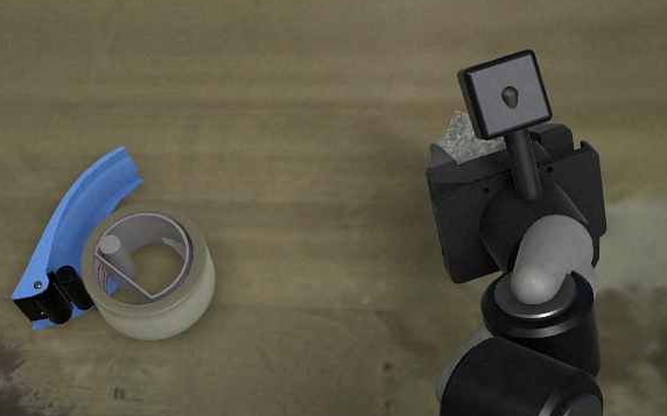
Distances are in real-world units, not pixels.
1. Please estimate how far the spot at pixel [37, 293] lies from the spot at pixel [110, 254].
approx. 5.9 centimetres
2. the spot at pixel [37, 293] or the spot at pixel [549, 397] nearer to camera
the spot at pixel [549, 397]
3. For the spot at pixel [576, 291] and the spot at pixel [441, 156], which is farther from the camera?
the spot at pixel [441, 156]
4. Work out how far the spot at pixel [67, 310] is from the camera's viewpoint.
approx. 85.7 centimetres
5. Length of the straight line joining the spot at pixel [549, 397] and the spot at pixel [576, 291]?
approx. 7.9 centimetres
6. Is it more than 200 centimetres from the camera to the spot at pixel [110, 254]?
no
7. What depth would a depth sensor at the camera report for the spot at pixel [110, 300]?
approx. 81.9 centimetres
